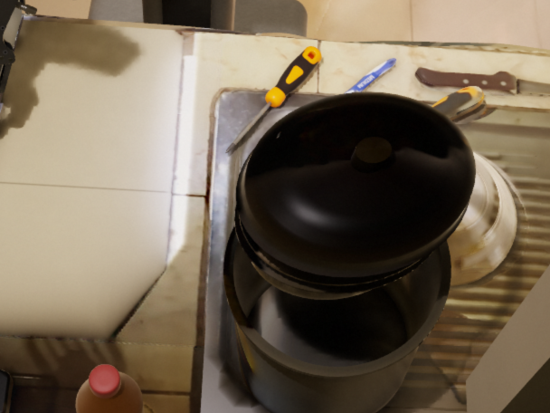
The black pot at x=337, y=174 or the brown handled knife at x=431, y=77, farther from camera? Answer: brown handled knife
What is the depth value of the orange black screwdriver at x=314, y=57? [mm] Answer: 1405
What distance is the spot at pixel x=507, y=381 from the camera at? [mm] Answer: 636
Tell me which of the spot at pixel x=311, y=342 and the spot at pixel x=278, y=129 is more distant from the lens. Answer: spot at pixel x=311, y=342
